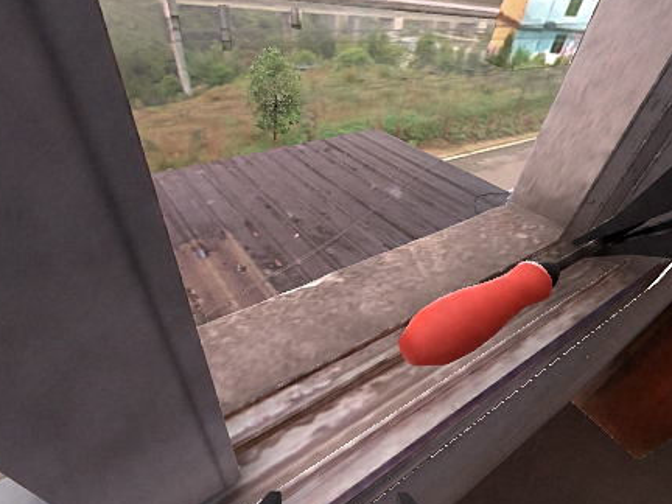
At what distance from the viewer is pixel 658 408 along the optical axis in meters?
0.88

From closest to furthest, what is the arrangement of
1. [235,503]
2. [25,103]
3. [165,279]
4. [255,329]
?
[25,103] → [165,279] → [235,503] → [255,329]

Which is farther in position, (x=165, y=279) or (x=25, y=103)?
(x=165, y=279)

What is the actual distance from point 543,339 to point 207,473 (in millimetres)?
216

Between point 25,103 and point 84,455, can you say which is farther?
point 84,455

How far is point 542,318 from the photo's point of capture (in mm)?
245

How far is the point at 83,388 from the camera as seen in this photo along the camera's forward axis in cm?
8.6

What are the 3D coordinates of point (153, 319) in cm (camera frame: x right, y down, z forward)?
(-4.1, 1.7, 8.6)

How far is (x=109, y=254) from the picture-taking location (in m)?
0.07

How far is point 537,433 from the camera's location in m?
1.00

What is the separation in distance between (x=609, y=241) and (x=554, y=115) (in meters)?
0.17

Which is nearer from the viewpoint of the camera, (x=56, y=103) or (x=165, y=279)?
(x=56, y=103)

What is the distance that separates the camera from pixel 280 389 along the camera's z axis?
206mm

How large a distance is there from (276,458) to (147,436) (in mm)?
87

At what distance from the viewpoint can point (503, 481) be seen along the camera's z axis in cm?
89.3

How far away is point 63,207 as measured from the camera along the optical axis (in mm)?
64

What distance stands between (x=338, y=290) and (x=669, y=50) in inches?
11.06

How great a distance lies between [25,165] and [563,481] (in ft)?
4.02

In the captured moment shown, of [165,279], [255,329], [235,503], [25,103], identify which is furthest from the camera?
[255,329]

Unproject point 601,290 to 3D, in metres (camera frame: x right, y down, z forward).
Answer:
(0.208, 0.034, 0.285)

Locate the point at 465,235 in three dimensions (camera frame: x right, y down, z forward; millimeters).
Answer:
(120, -10, 344)

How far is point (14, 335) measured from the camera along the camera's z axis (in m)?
0.07

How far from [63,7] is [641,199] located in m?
0.23
